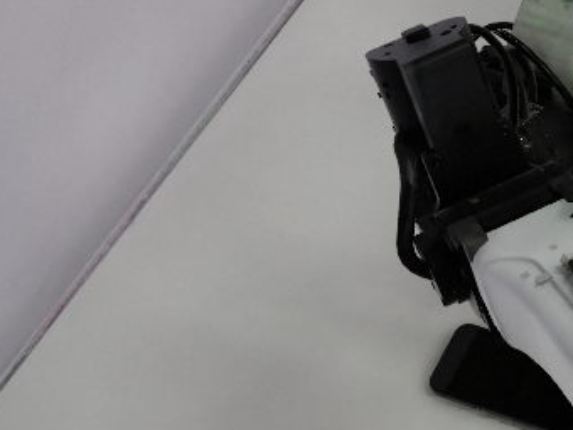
<question>What is the direct line distance between point <213, 134> and point <9, 419>?
Options: 147 cm | 72 cm | 302 cm | 35 cm</question>
<answer>35 cm</answer>
<question>Tell me how far it is between point <396, 171> and point <310, 346>.
Options: 12 cm | 21 cm | 7 cm</question>
<answer>21 cm</answer>
<question>How much distance separates the camera from point <336, 353>?
Options: 45 cm | 91 cm</question>
<answer>91 cm</answer>
